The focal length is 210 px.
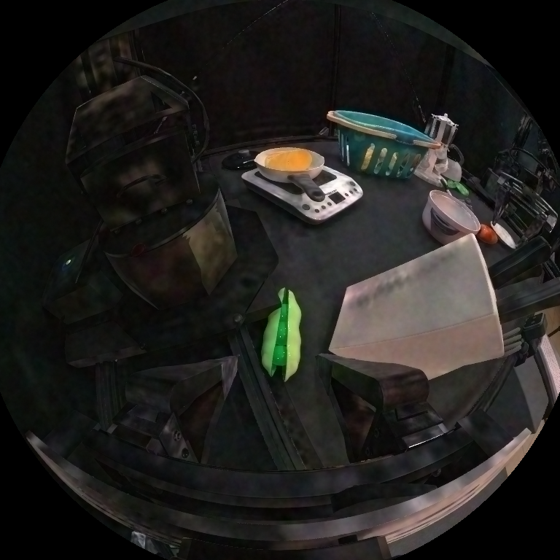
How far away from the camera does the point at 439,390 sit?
15.5cm

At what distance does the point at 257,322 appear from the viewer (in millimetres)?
212

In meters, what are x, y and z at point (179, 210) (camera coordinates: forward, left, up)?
(0.143, 0.078, 0.054)

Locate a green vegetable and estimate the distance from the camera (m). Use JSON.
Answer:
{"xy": [281, 319], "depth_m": 0.192}

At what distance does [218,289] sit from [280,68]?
60.5cm

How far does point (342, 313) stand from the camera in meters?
0.188

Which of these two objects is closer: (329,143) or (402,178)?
(402,178)

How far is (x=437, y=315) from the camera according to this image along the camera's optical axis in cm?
10.0

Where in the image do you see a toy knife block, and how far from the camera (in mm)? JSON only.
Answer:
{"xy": [389, 311], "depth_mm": 138}

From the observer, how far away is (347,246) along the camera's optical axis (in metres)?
0.275

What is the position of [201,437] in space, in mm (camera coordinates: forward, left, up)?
(73, 37, -73)

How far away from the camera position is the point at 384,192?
0.371 meters

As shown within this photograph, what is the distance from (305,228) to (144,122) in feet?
0.803

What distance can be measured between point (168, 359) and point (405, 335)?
0.215m

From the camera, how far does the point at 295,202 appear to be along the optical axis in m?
0.279

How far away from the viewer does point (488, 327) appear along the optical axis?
72mm

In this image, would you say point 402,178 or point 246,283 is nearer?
point 246,283

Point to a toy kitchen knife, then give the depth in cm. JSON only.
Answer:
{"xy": [497, 275], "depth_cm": 7.8}

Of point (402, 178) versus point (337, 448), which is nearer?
point (337, 448)

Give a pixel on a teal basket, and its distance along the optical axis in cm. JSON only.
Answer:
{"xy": [408, 138], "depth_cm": 30.1}

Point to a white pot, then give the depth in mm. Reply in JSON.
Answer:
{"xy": [437, 216], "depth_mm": 258}

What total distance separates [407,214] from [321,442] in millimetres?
384
